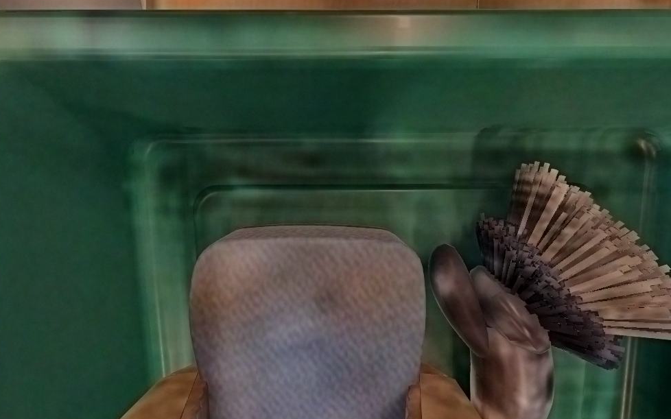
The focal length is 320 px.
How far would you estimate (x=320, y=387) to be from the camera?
10.3cm

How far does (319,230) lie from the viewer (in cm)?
11.1

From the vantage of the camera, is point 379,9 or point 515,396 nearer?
point 379,9

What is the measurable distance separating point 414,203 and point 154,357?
14.2cm

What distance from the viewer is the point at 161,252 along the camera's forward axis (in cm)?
14.8

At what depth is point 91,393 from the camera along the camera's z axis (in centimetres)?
11.7

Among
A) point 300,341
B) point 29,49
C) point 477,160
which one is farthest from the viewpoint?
point 477,160

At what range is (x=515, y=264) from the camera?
0.379 ft

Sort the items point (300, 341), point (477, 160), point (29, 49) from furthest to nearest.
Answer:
1. point (477, 160)
2. point (300, 341)
3. point (29, 49)

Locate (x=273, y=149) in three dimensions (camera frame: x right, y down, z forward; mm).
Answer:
(-28, -27, 145)

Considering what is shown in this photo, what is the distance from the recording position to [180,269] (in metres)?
0.149

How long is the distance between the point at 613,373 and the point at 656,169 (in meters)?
0.100

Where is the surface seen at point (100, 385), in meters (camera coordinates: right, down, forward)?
(-0.089, 0.067, 0.121)

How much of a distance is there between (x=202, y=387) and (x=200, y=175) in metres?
0.087

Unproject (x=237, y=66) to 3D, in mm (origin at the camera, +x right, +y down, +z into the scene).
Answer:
(-24, -34, 77)

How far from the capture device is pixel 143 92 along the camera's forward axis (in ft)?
0.307

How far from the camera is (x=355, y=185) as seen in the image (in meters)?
0.147

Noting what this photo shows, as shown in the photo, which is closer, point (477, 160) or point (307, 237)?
point (307, 237)

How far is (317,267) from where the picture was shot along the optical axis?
9.9 cm

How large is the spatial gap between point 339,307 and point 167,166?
0.335 feet

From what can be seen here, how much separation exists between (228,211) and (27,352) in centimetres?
7.8

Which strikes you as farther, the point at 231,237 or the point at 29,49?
the point at 231,237

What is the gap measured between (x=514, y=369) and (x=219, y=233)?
0.428 ft
